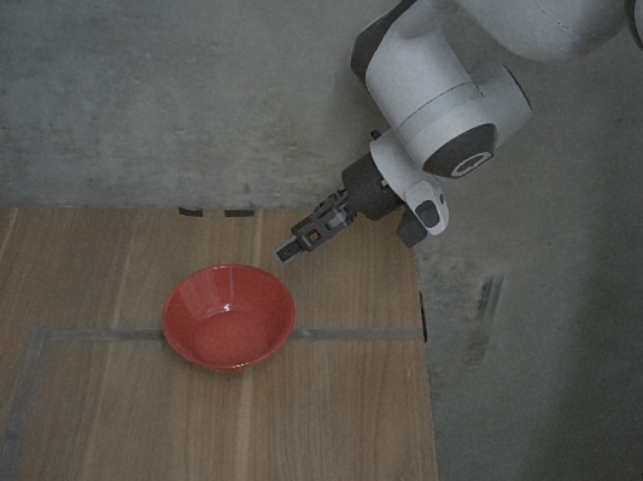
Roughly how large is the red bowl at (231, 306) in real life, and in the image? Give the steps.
Physical span ≈ 16.0 cm
Edges: (161, 318), (295, 318)
Span in the image = 295 - 161 = 134 px
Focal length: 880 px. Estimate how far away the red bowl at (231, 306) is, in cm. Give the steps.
Depth = focal length × physical span / span in the image = 880 × 16.0 / 134 = 105.1 cm
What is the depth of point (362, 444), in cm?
100.5
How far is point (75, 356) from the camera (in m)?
1.074
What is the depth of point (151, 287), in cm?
115.3
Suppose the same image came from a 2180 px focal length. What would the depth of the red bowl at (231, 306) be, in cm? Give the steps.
Depth = focal length × physical span / span in the image = 2180 × 16.0 / 134 = 260.3 cm
